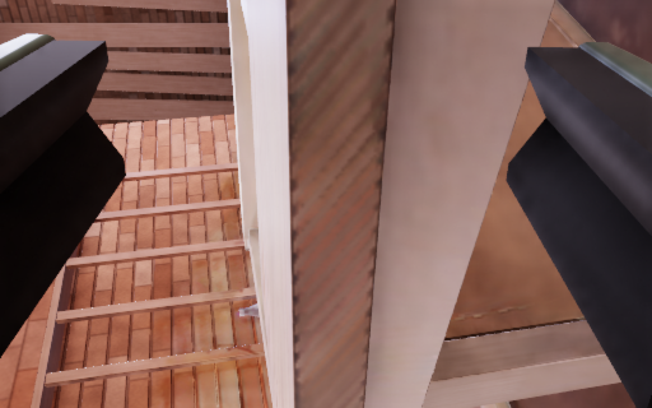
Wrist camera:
Along the camera's viewing axis, the surface at (x=15, y=241) is 68 mm out.
The surface at (x=504, y=47) has a depth from the camera of 150 mm.
The surface at (x=376, y=49) lies at a distance from the surface at (x=596, y=283) of about 56 mm.
